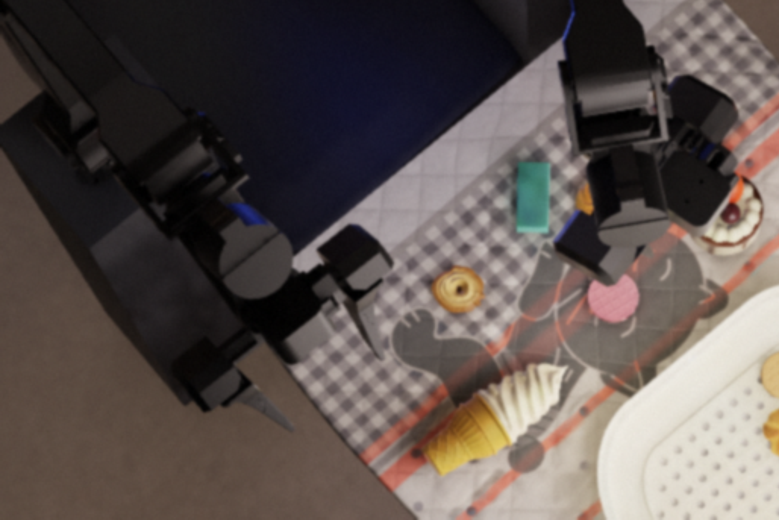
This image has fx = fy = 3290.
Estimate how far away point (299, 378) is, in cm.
285.7
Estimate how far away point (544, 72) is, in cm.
291.7
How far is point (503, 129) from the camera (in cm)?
290.5
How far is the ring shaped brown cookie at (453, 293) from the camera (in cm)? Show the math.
Actual span ≈ 4.3 cm
Edges: (439, 303), (480, 276)
Apparent span = √((480 − 439)² + (303 − 276)²) = 49 px
Distance from the camera = focal length × actual span ÷ apparent span = 3290 × 4.3 ÷ 49 = 288.7 cm
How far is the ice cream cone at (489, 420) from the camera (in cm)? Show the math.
Actual span ≈ 14.2 cm
Edges: (428, 462), (565, 371)
Apparent span = √((565 − 428)² + (462 − 371)²) = 164 px
Distance from the camera = focal length × actual span ÷ apparent span = 3290 × 14.2 ÷ 164 = 284.9 cm
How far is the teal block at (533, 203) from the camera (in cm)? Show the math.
Actual span ≈ 6.2 cm
Edges: (533, 162), (533, 231)
Apparent span = 231 − 162 = 69 px
Distance from the camera = focal length × actual span ÷ apparent span = 3290 × 6.2 ÷ 69 = 295.6 cm
